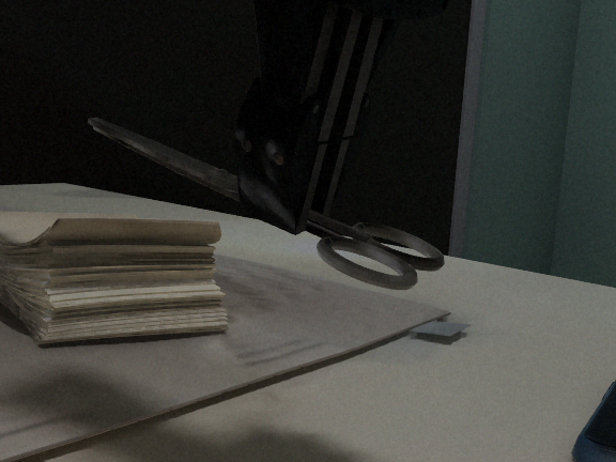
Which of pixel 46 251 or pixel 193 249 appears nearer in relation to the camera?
pixel 46 251

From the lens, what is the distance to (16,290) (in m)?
0.495

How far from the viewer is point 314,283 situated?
69.2cm

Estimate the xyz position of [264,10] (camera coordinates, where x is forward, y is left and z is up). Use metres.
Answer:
(0.269, 0.014, 0.073)

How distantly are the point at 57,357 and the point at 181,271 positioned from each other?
101 mm

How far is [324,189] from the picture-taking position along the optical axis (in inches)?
12.68

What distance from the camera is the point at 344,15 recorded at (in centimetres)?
28.4

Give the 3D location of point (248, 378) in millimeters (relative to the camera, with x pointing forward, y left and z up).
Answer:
(445, 33, -81)

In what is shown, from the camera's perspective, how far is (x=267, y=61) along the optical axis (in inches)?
11.16

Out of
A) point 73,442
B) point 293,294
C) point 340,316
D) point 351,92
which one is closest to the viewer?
point 351,92

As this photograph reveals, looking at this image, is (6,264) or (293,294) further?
(293,294)

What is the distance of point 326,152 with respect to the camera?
319 millimetres

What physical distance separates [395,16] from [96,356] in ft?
0.882

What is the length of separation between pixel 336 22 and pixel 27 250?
10.97 inches

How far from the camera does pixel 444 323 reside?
0.596 meters

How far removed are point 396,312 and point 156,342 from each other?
200 mm

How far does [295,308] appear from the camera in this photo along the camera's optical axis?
1.968 feet
